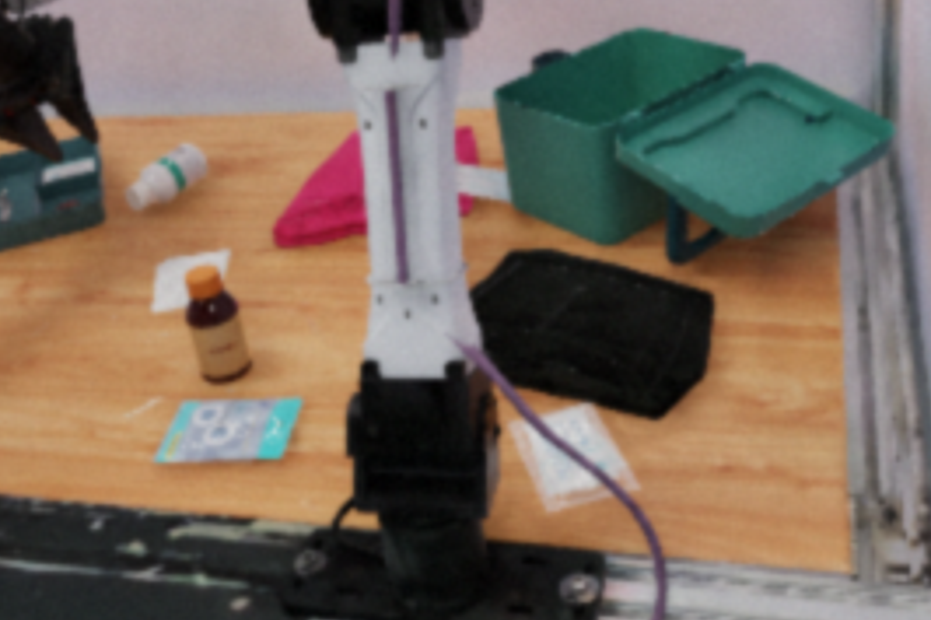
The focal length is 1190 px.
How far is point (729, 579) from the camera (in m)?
0.723
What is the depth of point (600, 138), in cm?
104.8
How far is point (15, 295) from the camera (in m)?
1.184
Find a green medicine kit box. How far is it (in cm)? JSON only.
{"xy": [757, 131], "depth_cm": 108.1}
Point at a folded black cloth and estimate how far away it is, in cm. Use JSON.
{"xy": [628, 317], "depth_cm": 96.1}
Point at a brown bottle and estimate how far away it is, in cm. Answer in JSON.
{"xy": [201, 317], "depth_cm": 96.2}
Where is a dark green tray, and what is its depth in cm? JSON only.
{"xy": [15, 169], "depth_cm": 145.8}
